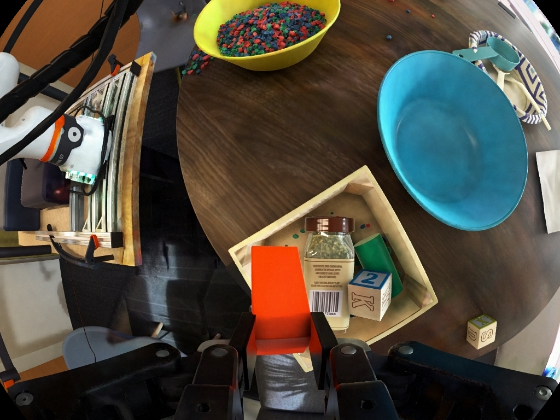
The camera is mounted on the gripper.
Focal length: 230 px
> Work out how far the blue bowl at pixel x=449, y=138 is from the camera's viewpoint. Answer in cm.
20.2 cm
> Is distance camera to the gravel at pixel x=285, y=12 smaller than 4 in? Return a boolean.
false
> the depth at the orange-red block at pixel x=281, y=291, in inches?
4.4 in
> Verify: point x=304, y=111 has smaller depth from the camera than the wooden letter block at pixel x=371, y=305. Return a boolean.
false
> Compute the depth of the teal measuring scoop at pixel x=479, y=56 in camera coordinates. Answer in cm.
15.5 cm
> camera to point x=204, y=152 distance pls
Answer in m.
0.262 m
